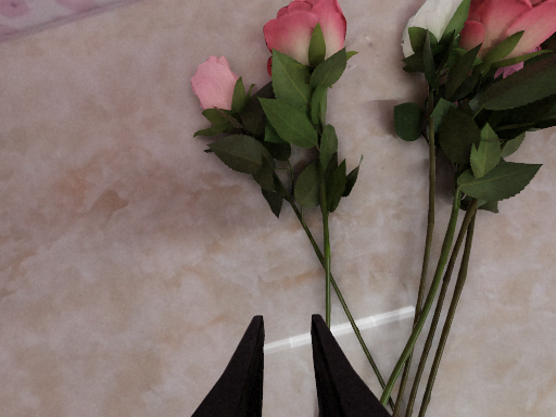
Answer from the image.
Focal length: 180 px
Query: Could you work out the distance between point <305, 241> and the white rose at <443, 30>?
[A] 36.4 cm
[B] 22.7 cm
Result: B
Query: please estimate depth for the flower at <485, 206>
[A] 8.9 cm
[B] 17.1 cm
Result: B
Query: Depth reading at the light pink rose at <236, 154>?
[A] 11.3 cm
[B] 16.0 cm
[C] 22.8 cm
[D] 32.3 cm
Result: B
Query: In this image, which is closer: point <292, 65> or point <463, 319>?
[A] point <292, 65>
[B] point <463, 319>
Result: A
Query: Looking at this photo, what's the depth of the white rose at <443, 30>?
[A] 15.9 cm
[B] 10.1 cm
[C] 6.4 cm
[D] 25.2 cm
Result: A
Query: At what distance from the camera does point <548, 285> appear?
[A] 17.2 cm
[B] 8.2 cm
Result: A
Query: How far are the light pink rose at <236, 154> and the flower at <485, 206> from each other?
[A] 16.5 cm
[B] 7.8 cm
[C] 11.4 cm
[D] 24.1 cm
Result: D
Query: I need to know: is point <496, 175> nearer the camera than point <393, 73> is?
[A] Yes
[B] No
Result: A
